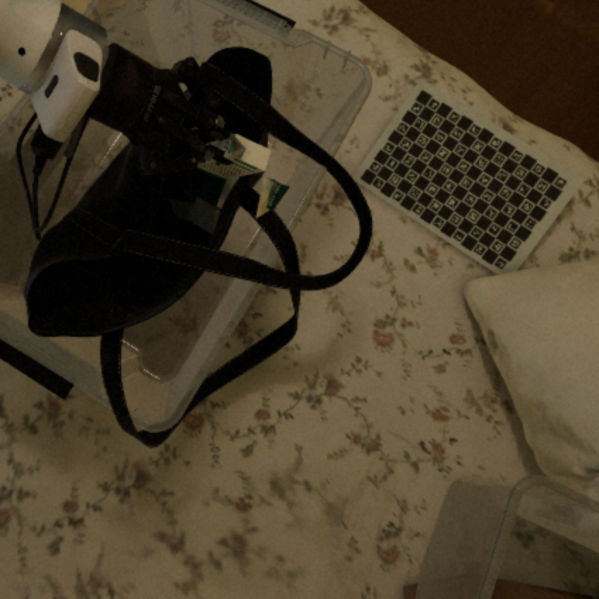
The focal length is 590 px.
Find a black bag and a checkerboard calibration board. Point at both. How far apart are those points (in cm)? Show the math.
Black bag: at (117, 229), depth ~ 76.5 cm
Checkerboard calibration board: at (465, 189), depth ~ 97.9 cm
Difference across the image ~ 53.7 cm
Depth difference = 97.9 - 76.5 = 21.4 cm
Total distance = sqrt(difference across the image**2 + depth difference**2) = sqrt(53.7**2 + 21.4**2) = 57.8 cm
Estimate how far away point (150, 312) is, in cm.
72.7
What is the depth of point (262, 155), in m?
0.644
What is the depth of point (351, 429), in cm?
92.1
